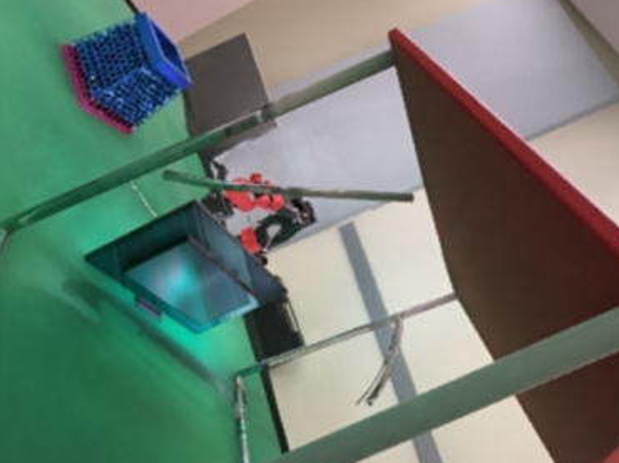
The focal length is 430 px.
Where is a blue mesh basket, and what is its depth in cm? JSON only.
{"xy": [117, 64], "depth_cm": 73.9}
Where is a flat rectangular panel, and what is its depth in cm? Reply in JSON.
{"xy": [208, 273], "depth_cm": 62.5}
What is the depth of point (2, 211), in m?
0.476
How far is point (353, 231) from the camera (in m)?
2.237
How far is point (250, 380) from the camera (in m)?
0.893
